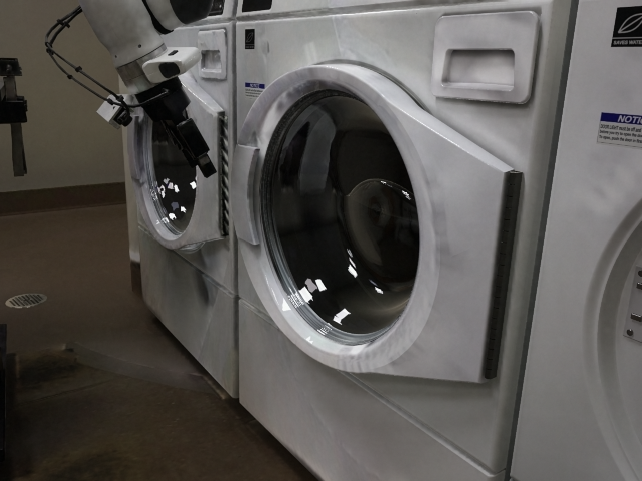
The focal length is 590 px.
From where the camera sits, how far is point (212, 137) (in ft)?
3.968

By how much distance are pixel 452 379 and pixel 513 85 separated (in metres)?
0.358

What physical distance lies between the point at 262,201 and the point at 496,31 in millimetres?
558

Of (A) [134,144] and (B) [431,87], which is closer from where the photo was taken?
(B) [431,87]

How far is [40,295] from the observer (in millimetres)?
2064

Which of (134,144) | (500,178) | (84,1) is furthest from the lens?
(134,144)

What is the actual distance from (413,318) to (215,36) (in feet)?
2.392

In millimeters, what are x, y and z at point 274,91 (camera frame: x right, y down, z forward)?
(-76, -242, 958)

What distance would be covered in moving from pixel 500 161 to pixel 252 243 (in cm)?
54.0

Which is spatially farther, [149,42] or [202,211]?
[202,211]

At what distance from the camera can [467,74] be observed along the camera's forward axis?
690 millimetres

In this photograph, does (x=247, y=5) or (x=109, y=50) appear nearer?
(x=109, y=50)

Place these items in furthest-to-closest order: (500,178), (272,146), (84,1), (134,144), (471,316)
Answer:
1. (134,144)
2. (272,146)
3. (84,1)
4. (471,316)
5. (500,178)

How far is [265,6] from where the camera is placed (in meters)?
1.025

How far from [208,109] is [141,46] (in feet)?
1.008

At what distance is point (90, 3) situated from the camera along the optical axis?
0.863 metres

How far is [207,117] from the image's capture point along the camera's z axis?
47.74 inches

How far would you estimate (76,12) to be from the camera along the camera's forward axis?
0.954 metres

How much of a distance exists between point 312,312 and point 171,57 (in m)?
0.475

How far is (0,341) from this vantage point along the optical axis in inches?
60.77

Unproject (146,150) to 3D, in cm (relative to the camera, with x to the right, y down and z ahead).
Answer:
(-48.6, -25.2, 164.9)

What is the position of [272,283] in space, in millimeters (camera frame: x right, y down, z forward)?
(-87, 78, 1068)

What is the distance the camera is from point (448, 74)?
71.3 centimetres
